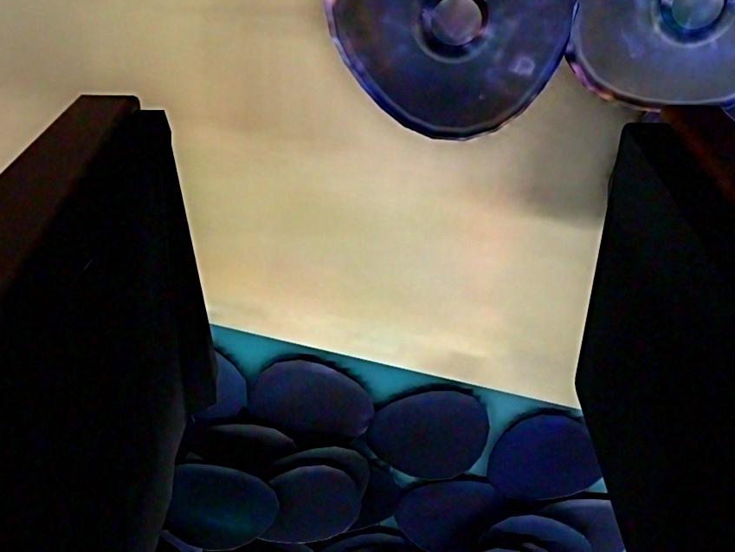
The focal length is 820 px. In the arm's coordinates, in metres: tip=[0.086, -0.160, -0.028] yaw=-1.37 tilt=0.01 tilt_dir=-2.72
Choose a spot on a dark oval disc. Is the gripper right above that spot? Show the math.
Dark oval disc: pixel (440, 434)
Spot straight below the gripper: (386, 80)
Gap right in the image ≈ 0.010 m
Gap up in the image ≈ -0.060 m
Image right, in the arm's axes = (cos(yaw), sin(yaw)) = (cos(-1.37), sin(-1.37)) = (0.199, -0.980)
Image up, in the arm's axes = (-sin(yaw), cos(yaw)) = (0.980, 0.199)
Move = gap right · image right + gap up · image up = 0.010 · (0.199, -0.980) + (-0.060) · (0.980, 0.199) = (-0.057, -0.022) m
Target = tip + move = (0.086, -0.160) + (-0.057, -0.022) = (0.029, -0.182) m
Length of the move = √((-0.057)² + (-0.022)²) = 0.061 m
Lined up (within 0.02 m)? 0.061 ≥ 0.02, so no
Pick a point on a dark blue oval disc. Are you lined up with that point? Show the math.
Dark blue oval disc: pixel (558, 464)
Spot straight below the gripper: (386, 80)
Gap right in the image ≈ 0.030 m
Gap up in the image ≈ -0.066 m
Image right, in the arm's axes = (cos(yaw), sin(yaw)) = (cos(-1.37), sin(-1.37)) = (0.199, -0.980)
Image up, in the arm's axes = (-sin(yaw), cos(yaw)) = (0.980, 0.199)
Move = gap right · image right + gap up · image up = 0.030 · (0.199, -0.980) + (-0.066) · (0.980, 0.199) = (-0.059, -0.043) m
Target = tip + move = (0.086, -0.160) + (-0.059, -0.043) = (0.027, -0.203) m
Length of the move = √((-0.059)² + (-0.043)²) = 0.073 m
Lined up (within 0.02 m)? 0.073 ≥ 0.02, so no
